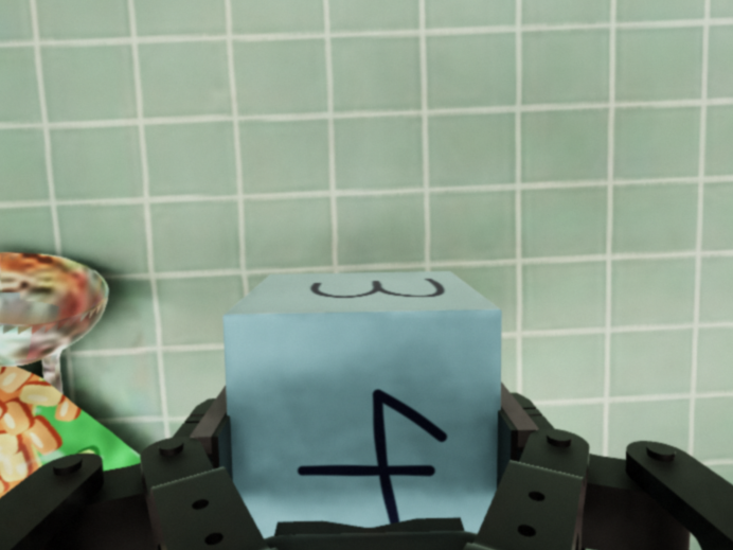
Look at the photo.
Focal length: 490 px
The distance between the lens and the silver ladle at column 37, row 308 is 241 mm.
The distance between the lens and the point at column 142, row 400 is 261 mm.
The distance between the lens and the point at column 513, row 65 is 238 mm.
The distance between the lens and the point at column 120, row 455 is 245 mm.
The distance between the lens and the point at column 591, row 173 is 247 mm.
The distance between the lens and the point at column 613, row 318 is 260 mm.
From the viewpoint of this photo, the point at column 464, row 245 is 252 mm away.
The silver ladle at column 37, row 308 and the point at column 591, row 173 sit about 287 mm from each other.
